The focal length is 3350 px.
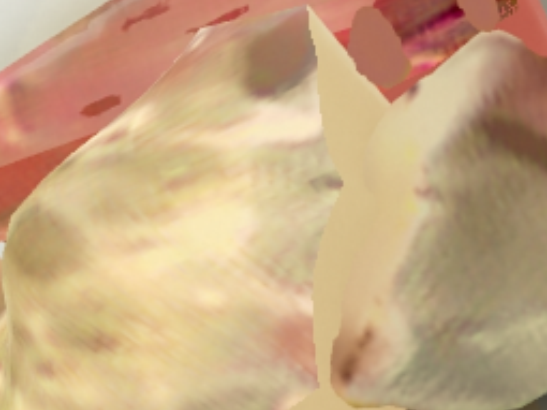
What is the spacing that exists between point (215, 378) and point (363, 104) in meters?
0.04

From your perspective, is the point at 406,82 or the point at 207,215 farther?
the point at 406,82

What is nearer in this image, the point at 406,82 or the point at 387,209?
the point at 387,209

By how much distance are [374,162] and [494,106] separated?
17 mm

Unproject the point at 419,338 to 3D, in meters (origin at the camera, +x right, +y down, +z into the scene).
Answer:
(0.018, 0.016, 0.405)

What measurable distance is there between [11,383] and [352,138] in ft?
0.17

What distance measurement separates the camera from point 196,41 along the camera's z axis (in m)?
0.42

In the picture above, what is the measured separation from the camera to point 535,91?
0.42m

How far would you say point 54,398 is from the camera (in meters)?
0.41

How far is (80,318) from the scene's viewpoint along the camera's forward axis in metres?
0.40

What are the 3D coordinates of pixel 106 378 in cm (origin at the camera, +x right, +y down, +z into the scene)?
(-2.0, 2.1, 40.3)

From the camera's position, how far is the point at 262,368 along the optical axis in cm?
40.1

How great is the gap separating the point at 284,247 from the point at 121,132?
0.03 m

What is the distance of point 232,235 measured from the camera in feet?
1.32

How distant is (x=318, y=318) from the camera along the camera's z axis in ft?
1.32

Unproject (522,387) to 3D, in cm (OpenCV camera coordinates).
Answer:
(3.0, 2.2, 40.0)

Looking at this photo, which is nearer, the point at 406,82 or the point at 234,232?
the point at 234,232

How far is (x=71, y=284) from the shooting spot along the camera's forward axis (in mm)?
402

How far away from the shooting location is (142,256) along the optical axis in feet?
1.32

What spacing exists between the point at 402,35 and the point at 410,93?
0.092 ft
